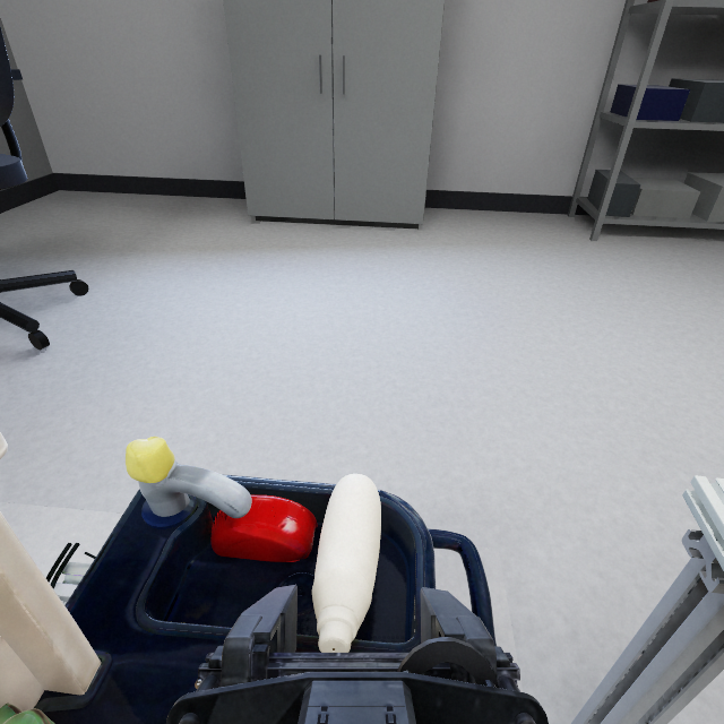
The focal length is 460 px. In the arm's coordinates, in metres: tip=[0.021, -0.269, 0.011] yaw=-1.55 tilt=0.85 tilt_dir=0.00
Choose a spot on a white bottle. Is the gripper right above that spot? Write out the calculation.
White bottle: pixel (338, 615)
Going straight down, the gripper lands at: (357, 659)
Offset right in the image ≈ -0.009 m
Offset up in the image ≈ 0.003 m
Image right, in the arm's axes = (cos(yaw), sin(yaw)) = (cos(-1.55), sin(-1.55)) = (0.021, -1.000)
Image up, in the arm's axes = (-sin(yaw), cos(yaw)) = (1.000, 0.021)
Move = offset right × image right + offset up × image up = -0.009 × (0.021, -1.000) + 0.003 × (1.000, 0.021) = (0.003, 0.009) m
Target = tip + move = (0.021, -0.269) + (0.003, 0.009) = (0.024, -0.260) m
Length of the move = √(0.003² + 0.009²) = 0.009 m
Lined up (within 0.02 m)? 0.009 < 0.02, so yes
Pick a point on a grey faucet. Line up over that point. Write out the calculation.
Grey faucet: pixel (154, 483)
Going straight down, the gripper lands at: (357, 659)
Offset right in the image ≈ -0.111 m
Offset up in the image ≈ 0.070 m
Image right, in the arm's axes = (cos(yaw), sin(yaw)) = (cos(-1.55), sin(-1.55)) = (0.021, -1.000)
Image up, in the arm's axes = (-sin(yaw), cos(yaw)) = (1.000, 0.021)
Move = offset right × image right + offset up × image up = -0.111 × (0.021, -1.000) + 0.070 × (1.000, 0.021) = (0.068, 0.112) m
Target = tip + move = (0.021, -0.269) + (0.068, 0.112) = (0.089, -0.157) m
Length of the move = √(0.068² + 0.112²) = 0.131 m
Lined up to begin with (within 0.02 m)? 0.131 ≥ 0.02, so no
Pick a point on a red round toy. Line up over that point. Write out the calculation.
Red round toy: pixel (286, 532)
Going straight down, the gripper lands at: (357, 659)
Offset right in the image ≈ -0.042 m
Offset up in the image ≈ 0.067 m
Image right, in the arm's axes = (cos(yaw), sin(yaw)) = (cos(-1.55), sin(-1.55)) = (0.021, -1.000)
Image up, in the arm's axes = (-sin(yaw), cos(yaw)) = (1.000, 0.021)
Move = offset right × image right + offset up × image up = -0.042 × (0.021, -1.000) + 0.067 × (1.000, 0.021) = (0.066, 0.043) m
Target = tip + move = (0.021, -0.269) + (0.066, 0.043) = (0.087, -0.226) m
Length of the move = √(0.066² + 0.043²) = 0.079 m
Lined up to begin with (within 0.02 m)? 0.079 ≥ 0.02, so no
